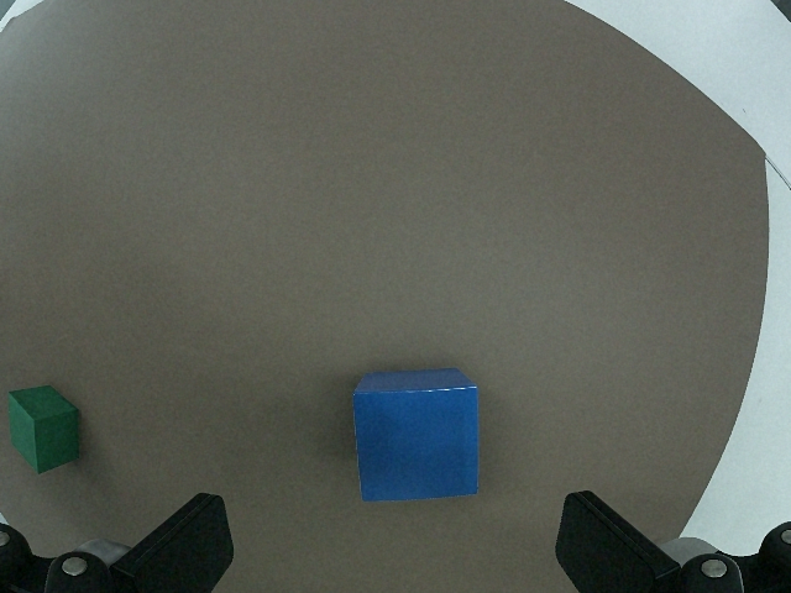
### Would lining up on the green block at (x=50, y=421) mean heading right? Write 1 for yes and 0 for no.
0

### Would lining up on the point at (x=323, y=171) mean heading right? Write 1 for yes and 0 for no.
0

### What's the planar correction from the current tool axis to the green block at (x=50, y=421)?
The alignment correction needed for the green block at (x=50, y=421) in the gripper's own frame is 251 millimetres left and 26 millimetres down.

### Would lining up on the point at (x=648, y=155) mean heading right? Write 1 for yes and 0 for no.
1

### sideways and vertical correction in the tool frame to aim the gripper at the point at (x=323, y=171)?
The alignment correction needed for the point at (x=323, y=171) in the tool frame is 41 millimetres left and 139 millimetres up.

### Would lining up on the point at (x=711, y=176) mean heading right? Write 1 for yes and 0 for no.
1

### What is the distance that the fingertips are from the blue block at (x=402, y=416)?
The blue block at (x=402, y=416) sits 48 millimetres from the gripper's fingertips.

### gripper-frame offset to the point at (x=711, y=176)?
Using the gripper's own axes, the move from the fingertips to the point at (x=711, y=176) is 257 millimetres right, 165 millimetres up and 88 millimetres forward.

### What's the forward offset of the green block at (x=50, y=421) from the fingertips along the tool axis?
To be level with the green block at (x=50, y=421), the gripper must still advance 65 millimetres.

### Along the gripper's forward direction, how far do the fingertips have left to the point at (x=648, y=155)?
The point at (x=648, y=155) lies ahead of the gripper tips, along the gripper axis, by 89 millimetres.

